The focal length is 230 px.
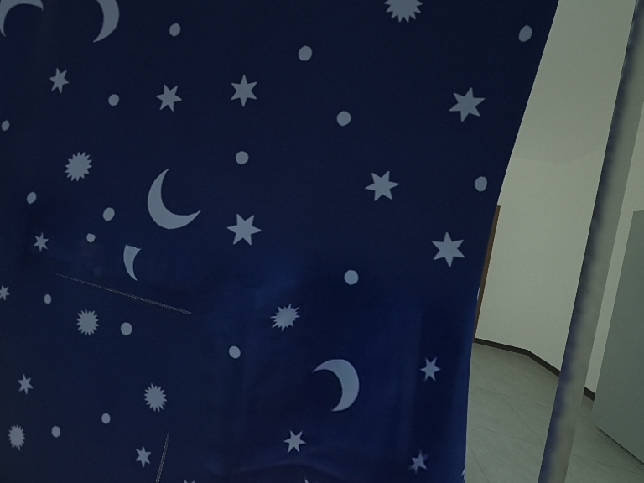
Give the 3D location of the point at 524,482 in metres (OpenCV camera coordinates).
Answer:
(1.163, 1.384, 1.330)

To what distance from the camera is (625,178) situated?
244 millimetres

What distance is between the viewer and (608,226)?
0.810 ft

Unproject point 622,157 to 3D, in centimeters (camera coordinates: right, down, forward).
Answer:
(31.8, -8.9, 24.5)

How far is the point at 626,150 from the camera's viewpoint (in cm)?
24.4

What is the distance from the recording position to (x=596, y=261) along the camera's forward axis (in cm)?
25.0

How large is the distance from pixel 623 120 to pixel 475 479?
187.5cm

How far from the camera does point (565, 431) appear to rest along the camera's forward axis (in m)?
0.25

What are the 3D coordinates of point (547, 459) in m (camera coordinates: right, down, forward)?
(0.253, 0.245, 0.261)

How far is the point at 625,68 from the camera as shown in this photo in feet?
0.83

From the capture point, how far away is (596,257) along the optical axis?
0.820 ft

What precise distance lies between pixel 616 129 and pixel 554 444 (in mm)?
352

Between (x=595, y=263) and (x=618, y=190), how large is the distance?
0.08m

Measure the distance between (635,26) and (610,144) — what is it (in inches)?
5.07

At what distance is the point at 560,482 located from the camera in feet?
0.83

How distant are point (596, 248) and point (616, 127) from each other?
13.3 cm

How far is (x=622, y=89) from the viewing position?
25.2 centimetres
